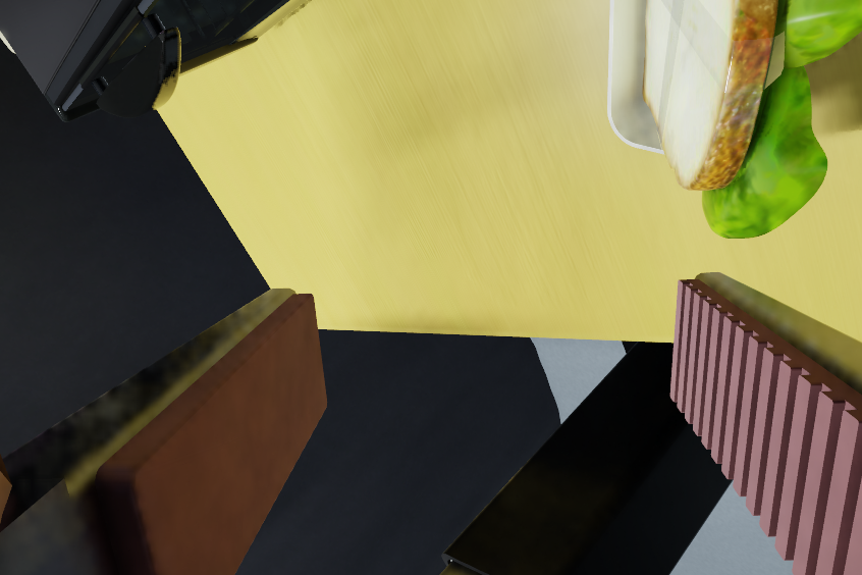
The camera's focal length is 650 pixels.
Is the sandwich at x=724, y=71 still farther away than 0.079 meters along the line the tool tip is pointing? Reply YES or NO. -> YES
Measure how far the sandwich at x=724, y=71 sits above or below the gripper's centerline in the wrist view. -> 0.051 meters up
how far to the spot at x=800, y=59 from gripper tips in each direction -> 0.112 meters right; 0.055 meters up; 0.157 meters forward
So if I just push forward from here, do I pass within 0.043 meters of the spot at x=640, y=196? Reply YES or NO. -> NO
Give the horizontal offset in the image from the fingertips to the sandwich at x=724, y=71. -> 0.084 meters right
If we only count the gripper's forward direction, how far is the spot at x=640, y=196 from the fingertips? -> 0.348 meters
